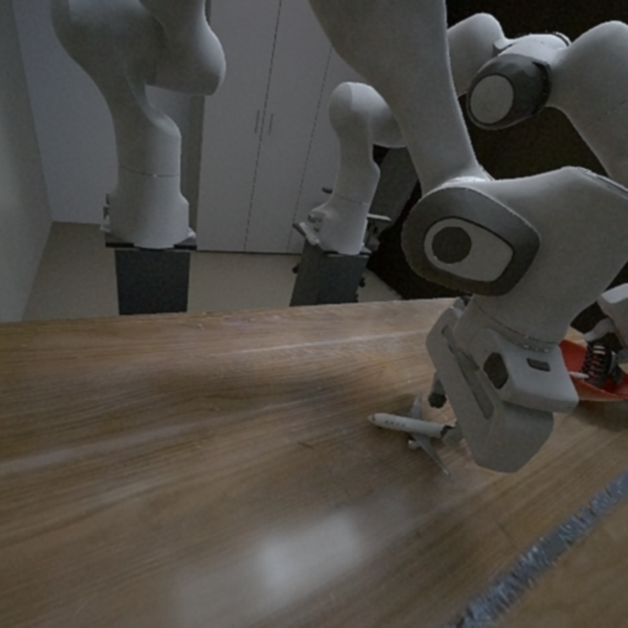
- How big is the depth gap between pixel (326, 331) and pixel (395, 418) in centimeters?
- about 16.9 centimetres
- the depth at pixel (331, 594) in centimeters?
- about 26.5 centimetres
- If I'm looking through this camera, how far away is pixel (601, 600) in centimeters?
- about 31.3 centimetres
- How far is pixel (453, 142) from where the picture was taken in centimeters?
- about 35.9 centimetres
- Are the camera and pixel (463, 134) separated by more than 24 centimetres?
- yes
- How far back from the lens is pixel (537, 537) in centimeters?
- about 35.0 centimetres
